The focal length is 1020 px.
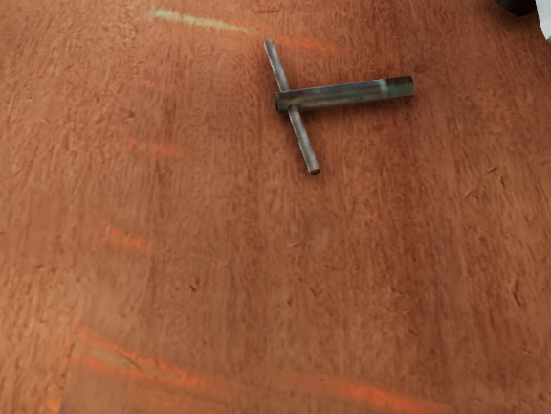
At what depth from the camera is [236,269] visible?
44.5cm

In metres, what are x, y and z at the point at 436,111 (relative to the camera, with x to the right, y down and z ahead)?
(0.085, -0.050, 0.534)

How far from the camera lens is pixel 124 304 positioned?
0.429 metres

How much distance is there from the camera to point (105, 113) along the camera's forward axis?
529mm

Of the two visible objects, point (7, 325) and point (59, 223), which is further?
point (59, 223)

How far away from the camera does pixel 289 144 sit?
513 mm

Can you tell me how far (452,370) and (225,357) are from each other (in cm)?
9.1

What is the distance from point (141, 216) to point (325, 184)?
0.293 feet

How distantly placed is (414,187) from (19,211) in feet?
0.609

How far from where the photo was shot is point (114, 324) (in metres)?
0.420

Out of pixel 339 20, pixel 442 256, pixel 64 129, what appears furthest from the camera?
pixel 339 20

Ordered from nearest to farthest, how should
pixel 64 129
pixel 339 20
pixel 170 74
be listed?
1. pixel 64 129
2. pixel 170 74
3. pixel 339 20

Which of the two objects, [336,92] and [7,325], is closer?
[7,325]

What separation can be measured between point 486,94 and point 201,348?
0.749ft

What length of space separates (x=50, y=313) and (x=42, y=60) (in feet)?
0.621

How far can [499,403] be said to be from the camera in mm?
390

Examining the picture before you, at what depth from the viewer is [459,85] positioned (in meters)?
0.552

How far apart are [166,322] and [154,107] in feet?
0.496

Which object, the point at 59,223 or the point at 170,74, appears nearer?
the point at 59,223

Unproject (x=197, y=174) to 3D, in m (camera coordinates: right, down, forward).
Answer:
(-0.038, -0.016, 0.494)

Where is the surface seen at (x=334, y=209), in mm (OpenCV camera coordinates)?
(27, 1, 476)

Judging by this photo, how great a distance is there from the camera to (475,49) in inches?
22.79

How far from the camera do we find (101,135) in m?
0.515
